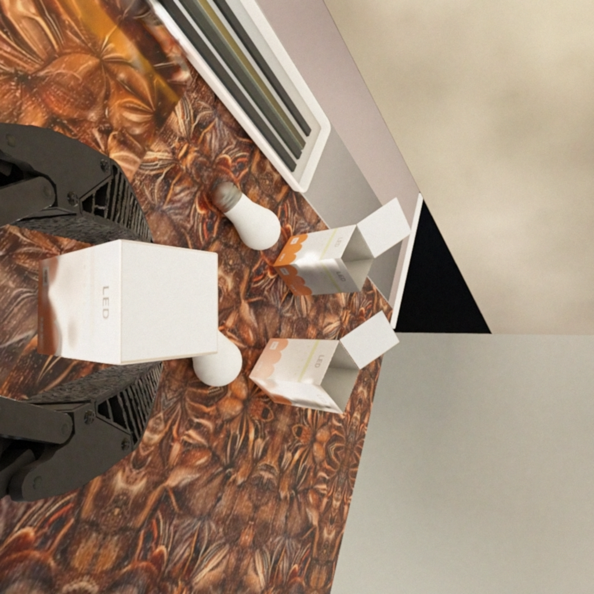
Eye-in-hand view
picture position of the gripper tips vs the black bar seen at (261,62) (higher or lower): Lower
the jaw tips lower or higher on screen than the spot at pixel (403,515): Higher
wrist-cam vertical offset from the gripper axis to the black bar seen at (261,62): Up by 24.9 cm
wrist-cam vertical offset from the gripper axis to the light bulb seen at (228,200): Up by 8.7 cm
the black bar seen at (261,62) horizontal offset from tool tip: Right by 1.3 cm
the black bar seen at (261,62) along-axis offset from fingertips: 22.6 cm
